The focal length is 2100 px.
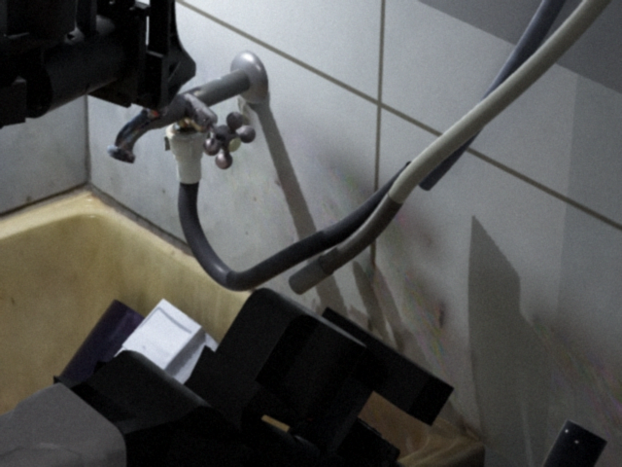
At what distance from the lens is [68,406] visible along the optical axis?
105.6 centimetres

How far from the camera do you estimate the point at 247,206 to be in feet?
6.584

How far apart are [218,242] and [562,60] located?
1.825 feet

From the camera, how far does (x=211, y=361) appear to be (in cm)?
112.3

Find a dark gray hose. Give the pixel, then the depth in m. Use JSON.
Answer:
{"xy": [354, 221], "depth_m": 1.788}

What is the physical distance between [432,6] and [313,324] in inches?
25.36

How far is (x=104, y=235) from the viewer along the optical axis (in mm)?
2202

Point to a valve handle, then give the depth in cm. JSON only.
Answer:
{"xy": [247, 132], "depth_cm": 186.3}

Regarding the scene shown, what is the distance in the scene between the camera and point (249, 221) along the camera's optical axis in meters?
2.012

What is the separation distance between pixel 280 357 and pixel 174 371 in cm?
97.1

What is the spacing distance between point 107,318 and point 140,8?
0.521 m

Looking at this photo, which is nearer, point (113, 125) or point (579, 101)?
point (579, 101)

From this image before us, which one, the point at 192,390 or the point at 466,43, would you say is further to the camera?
the point at 466,43

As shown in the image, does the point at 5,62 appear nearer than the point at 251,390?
No

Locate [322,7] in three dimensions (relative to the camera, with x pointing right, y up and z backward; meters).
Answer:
(0.010, 0.196, -1.822)

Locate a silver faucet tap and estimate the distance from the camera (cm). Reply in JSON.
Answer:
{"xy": [191, 133], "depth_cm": 188.5}

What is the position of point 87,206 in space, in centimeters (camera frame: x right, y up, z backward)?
(-23.5, 2.8, -221.5)

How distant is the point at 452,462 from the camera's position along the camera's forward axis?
5.937 ft

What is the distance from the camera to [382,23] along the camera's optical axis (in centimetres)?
176.5

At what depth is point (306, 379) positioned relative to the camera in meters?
1.119
